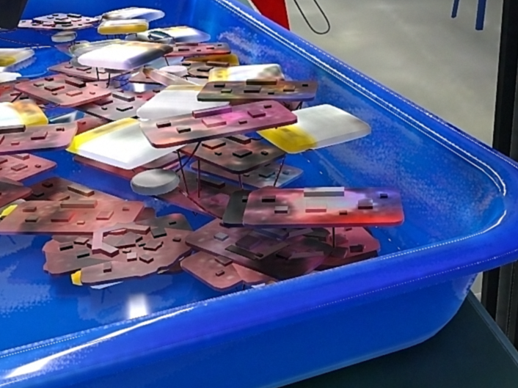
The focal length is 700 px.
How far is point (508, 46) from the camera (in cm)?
73.8
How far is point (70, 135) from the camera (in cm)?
16.8
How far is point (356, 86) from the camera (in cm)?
20.4
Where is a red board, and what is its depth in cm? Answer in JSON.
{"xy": [356, 209], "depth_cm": 14.6}
